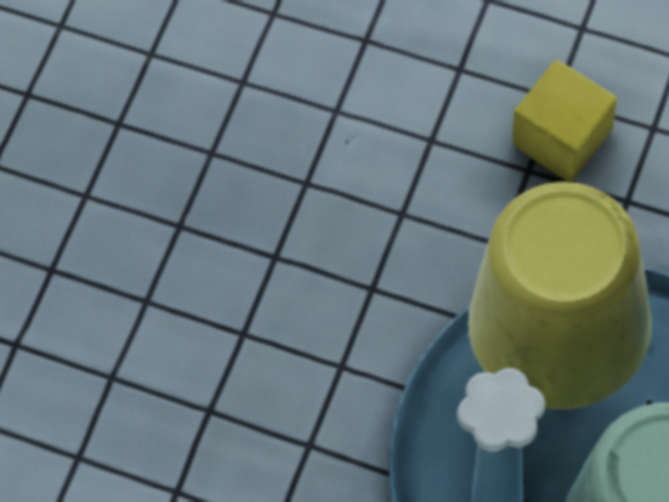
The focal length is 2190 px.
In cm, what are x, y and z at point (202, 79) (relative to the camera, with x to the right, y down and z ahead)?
(-6.2, -8.1, 103.1)

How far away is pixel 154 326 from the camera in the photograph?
0.98 metres

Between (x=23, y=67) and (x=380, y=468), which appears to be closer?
(x=380, y=468)

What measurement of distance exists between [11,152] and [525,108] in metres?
0.24

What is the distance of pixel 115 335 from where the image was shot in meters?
0.98

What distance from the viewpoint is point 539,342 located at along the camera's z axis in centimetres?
84.9

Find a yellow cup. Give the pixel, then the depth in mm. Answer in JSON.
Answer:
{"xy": [584, 253], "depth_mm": 835}

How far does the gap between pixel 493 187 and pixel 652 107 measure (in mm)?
83

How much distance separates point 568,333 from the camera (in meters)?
0.84

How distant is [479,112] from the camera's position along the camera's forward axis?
3.326ft

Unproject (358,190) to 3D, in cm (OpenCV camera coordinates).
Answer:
(1.1, -2.7, 100.2)

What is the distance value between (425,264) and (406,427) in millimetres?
79

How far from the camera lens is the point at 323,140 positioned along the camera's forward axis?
1014 millimetres

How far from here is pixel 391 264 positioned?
98.7 cm

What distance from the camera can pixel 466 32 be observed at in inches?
40.52

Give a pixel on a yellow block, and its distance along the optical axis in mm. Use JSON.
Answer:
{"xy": [581, 115], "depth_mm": 971}

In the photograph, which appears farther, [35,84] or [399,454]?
[35,84]

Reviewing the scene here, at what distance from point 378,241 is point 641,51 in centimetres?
15.4

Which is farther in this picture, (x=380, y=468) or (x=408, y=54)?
(x=408, y=54)
